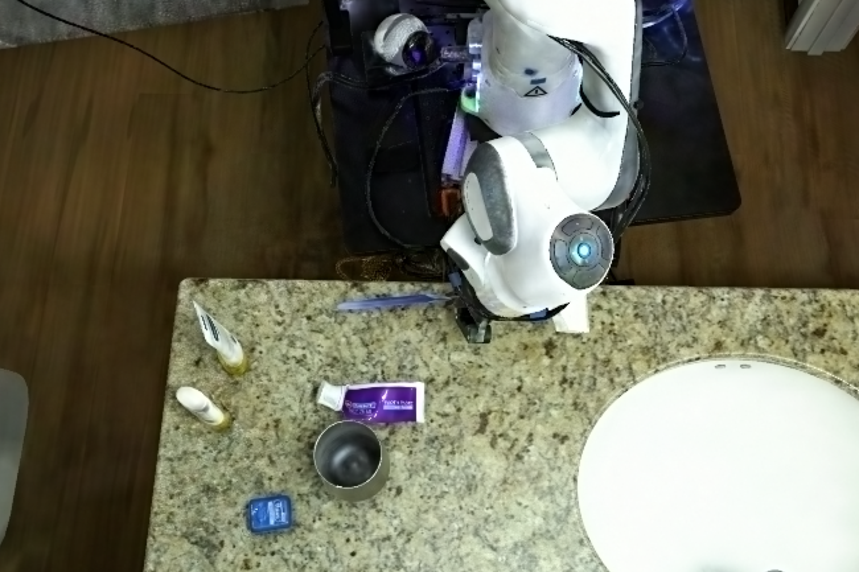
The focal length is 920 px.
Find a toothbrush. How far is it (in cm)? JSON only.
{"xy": [424, 297], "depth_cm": 118.9}
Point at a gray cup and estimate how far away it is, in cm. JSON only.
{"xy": [349, 448], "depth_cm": 115.4}
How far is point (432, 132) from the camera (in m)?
1.419
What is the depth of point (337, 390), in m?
1.156
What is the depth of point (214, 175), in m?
2.242
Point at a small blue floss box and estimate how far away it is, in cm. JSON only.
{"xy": [267, 510], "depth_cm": 112.1}
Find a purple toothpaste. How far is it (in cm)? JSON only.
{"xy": [379, 402], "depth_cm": 116.0}
